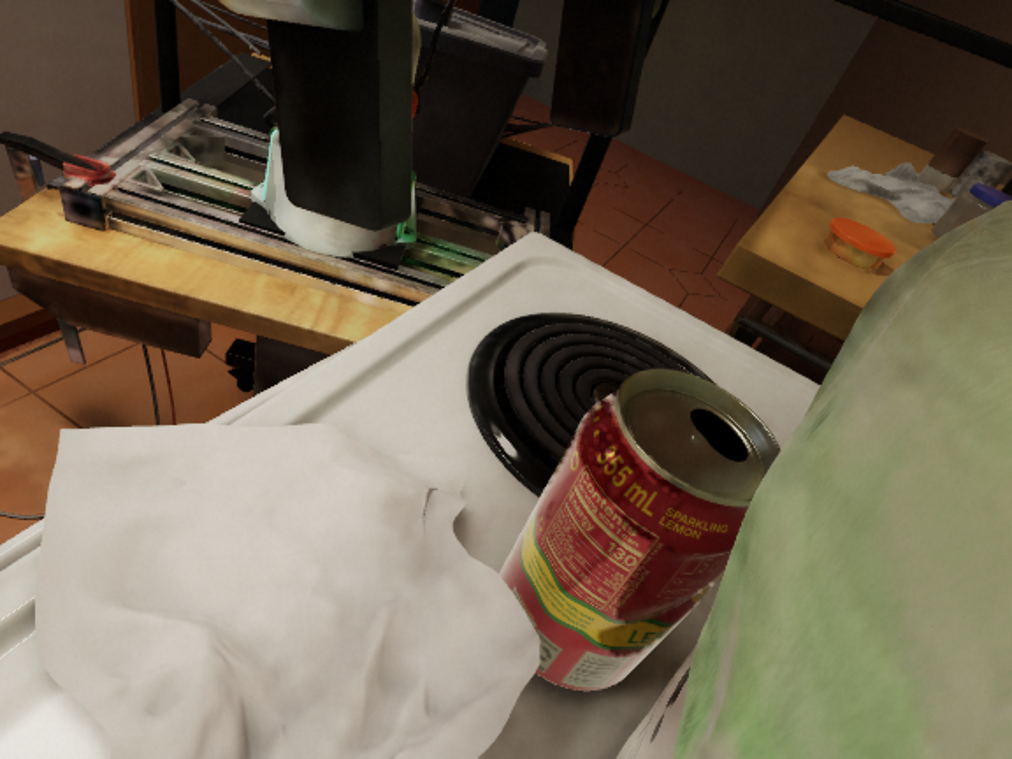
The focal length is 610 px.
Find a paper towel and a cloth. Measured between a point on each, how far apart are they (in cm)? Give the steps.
Paper towel: pixel (206, 640), depth ~ 20.3 cm
Cloth: pixel (923, 197), depth ~ 99.4 cm
Offset in the image plane ~ 87.8 cm
Depth offset = 99.4 - 20.3 = 79.1 cm
Distance = sqrt(offset in the image plane**2 + depth offset**2) = sqrt(87.8**2 + 79.1**2) = 118.2 cm
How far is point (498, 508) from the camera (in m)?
0.297
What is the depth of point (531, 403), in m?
0.346
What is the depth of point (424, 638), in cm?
20.7
